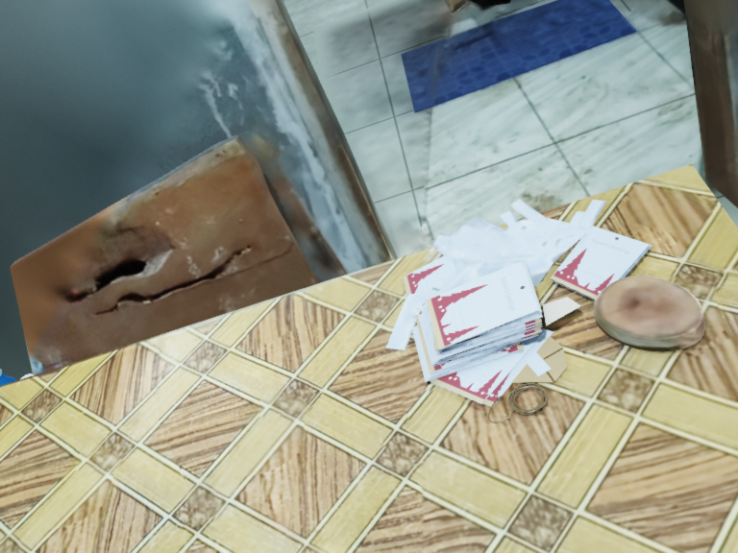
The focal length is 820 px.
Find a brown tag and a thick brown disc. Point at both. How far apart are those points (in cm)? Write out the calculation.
Brown tag: pixel (535, 371), depth: about 68.8 cm
Thick brown disc: pixel (673, 322), depth: about 66.0 cm
Gap in the image plane: about 11.4 cm
Depth gap = 68.8 - 66.0 = 2.8 cm
Total distance = sqrt(gap in the image plane^2 + depth gap^2) = sqrt(11.4^2 + 2.8^2) = 11.7 cm
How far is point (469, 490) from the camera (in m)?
0.632
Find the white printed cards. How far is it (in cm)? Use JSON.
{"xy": [594, 260], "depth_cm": 74.9}
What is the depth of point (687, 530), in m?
0.556
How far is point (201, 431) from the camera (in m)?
0.766
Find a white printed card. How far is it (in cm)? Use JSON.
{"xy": [464, 382], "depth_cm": 70.3}
